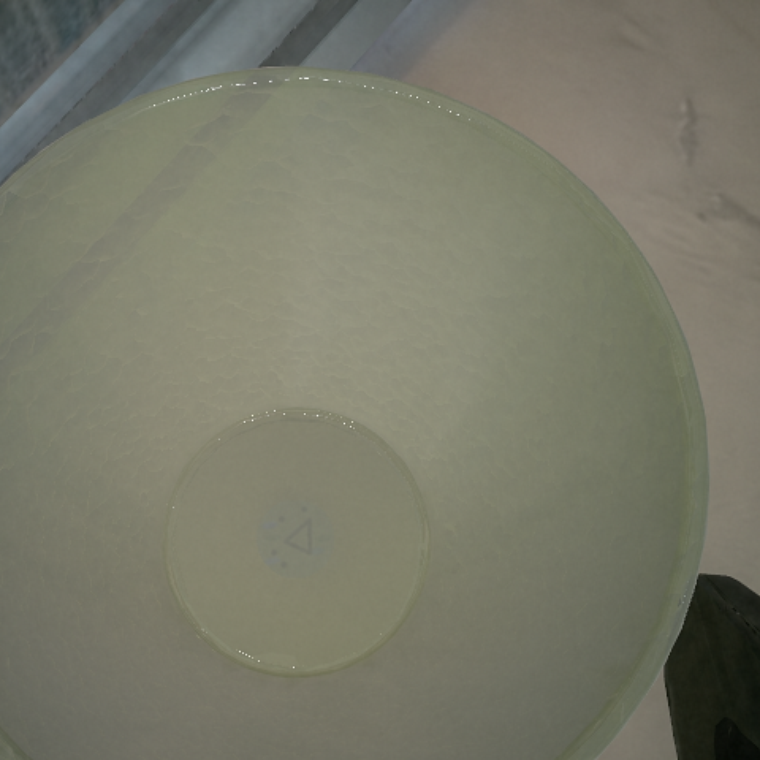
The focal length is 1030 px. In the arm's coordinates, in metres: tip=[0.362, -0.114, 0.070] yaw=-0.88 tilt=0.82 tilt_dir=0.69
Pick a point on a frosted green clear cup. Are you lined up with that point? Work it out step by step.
Frosted green clear cup: at (116, 442)
Going straight down, the gripper lands at: (259, 642)
Gap right in the image ≈ -0.022 m
Gap up in the image ≈ 0.030 m
Image right, in the arm's axes = (cos(yaw), sin(yaw)) = (cos(-0.88), sin(-0.88)) = (0.637, -0.771)
Image up, in the arm's axes = (-sin(yaw), cos(yaw)) = (0.771, 0.637)
Move = gap right × image right + gap up × image up = -0.022 × (0.637, -0.771) + 0.030 × (0.771, 0.637) = (0.009, 0.036) m
New position = tip + move = (0.362, -0.114) + (0.009, 0.036) = (0.371, -0.078) m
Distance to move = √(0.009² + 0.036²) = 0.037 m
Lined up (within 0.02 m)? 0.037 ≥ 0.02, so no
